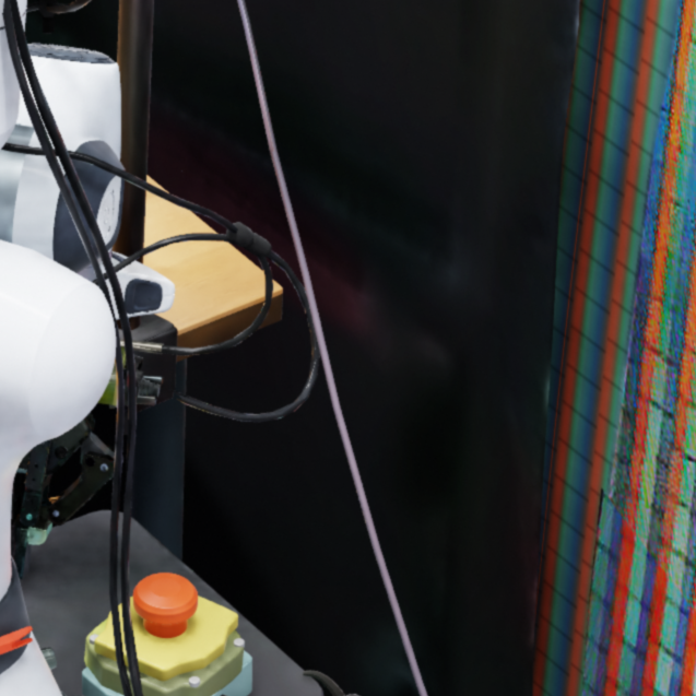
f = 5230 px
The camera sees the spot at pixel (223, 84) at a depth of 3.89 meters.
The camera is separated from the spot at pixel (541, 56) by 3.67 meters.
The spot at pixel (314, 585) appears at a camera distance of 4.10 meters.
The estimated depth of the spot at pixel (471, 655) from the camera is 4.03 meters.
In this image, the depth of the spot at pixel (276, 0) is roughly 3.82 meters.
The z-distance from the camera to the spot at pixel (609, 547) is 3.94 meters.
